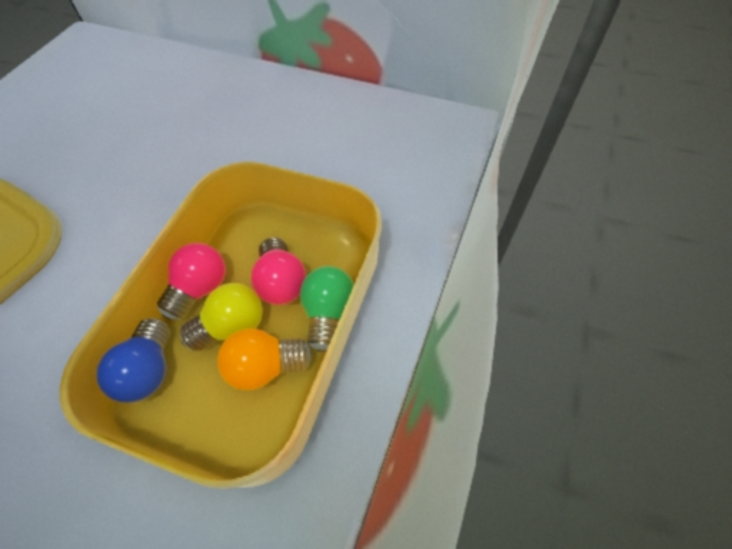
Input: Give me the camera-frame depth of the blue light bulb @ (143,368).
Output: 11.3 inches
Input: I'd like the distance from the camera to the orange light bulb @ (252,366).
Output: 11.2 inches
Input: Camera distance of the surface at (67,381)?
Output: 10.7 inches
